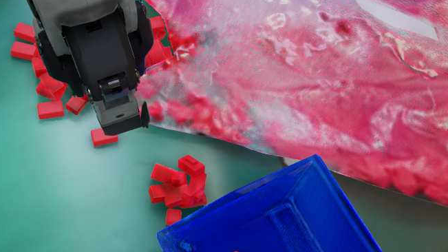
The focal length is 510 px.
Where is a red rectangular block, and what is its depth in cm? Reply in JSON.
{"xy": [57, 107], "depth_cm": 42.9}
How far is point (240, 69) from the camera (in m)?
0.424
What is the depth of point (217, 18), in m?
0.430
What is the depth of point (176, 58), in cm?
42.3
